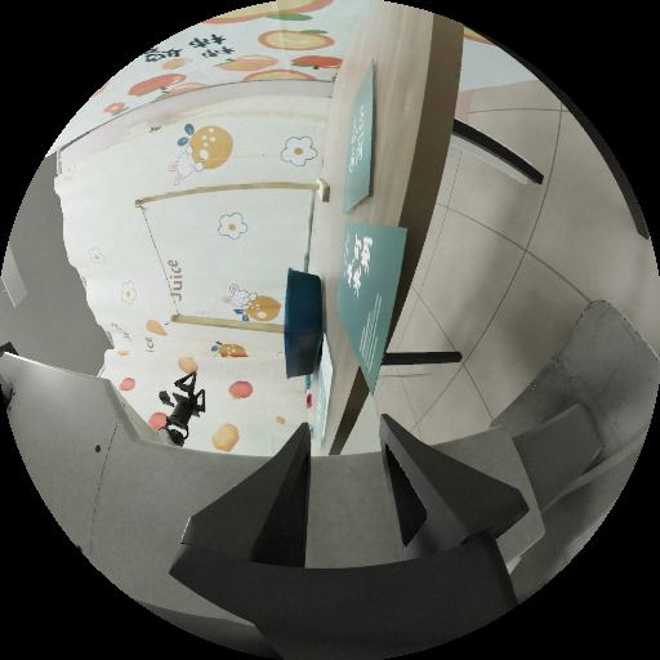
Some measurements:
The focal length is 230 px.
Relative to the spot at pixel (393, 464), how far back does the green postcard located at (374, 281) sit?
About 4.7 cm further away.
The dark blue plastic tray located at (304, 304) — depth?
Depth: 37.1 cm.
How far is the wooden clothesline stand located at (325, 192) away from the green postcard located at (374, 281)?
~30.1 cm
